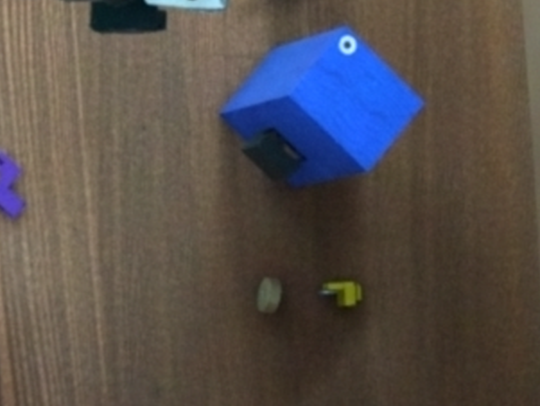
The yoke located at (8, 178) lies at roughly 3.5m from the camera.
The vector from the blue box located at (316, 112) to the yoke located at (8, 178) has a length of 0.3m.
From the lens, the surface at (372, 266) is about 3.7m away.
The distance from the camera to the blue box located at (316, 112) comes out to 3.5m.
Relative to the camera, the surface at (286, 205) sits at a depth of 3.7m.
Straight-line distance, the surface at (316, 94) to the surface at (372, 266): 0.3m.
